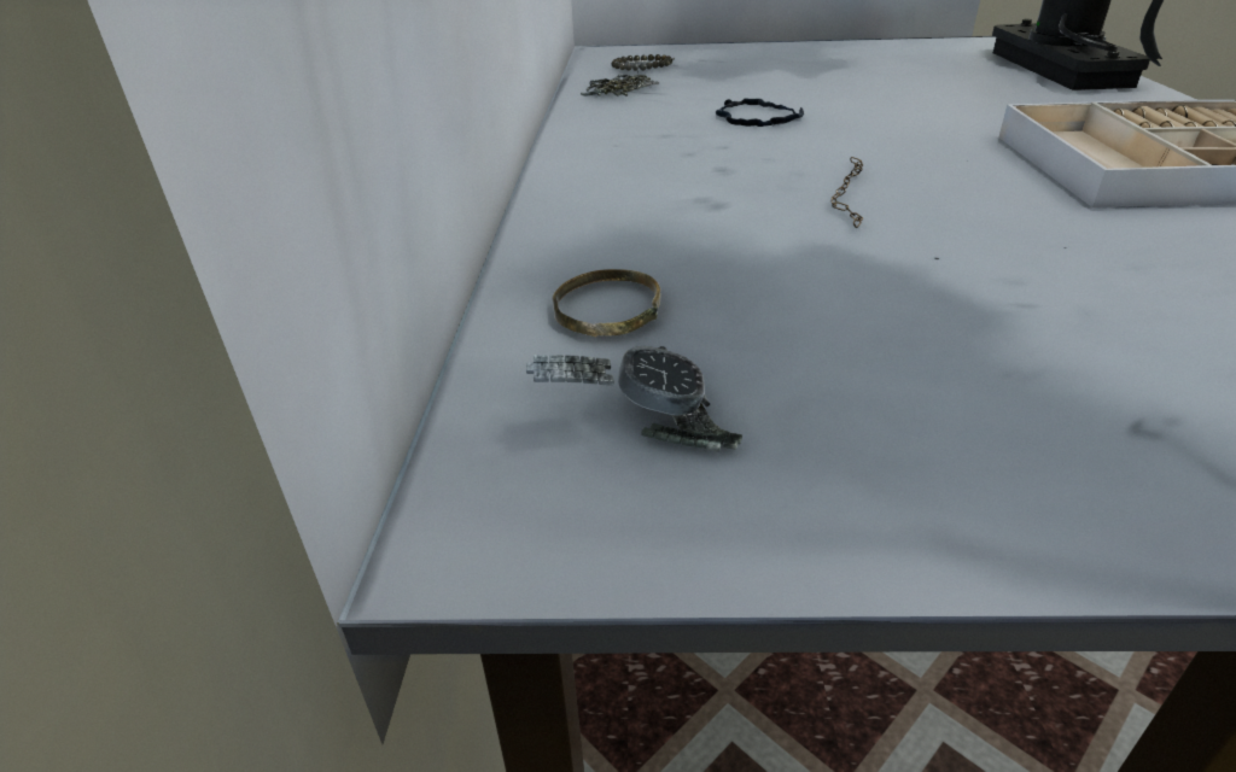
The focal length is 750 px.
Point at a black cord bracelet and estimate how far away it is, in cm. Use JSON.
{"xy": [750, 122], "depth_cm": 66.3}
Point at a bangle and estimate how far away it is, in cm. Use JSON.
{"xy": [614, 329], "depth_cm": 37.1}
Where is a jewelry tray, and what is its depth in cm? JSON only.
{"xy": [1119, 162], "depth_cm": 54.7}
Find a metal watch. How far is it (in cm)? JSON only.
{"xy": [654, 376], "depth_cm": 30.8}
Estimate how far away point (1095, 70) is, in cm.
71.5
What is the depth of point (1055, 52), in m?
0.751
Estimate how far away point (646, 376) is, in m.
0.306
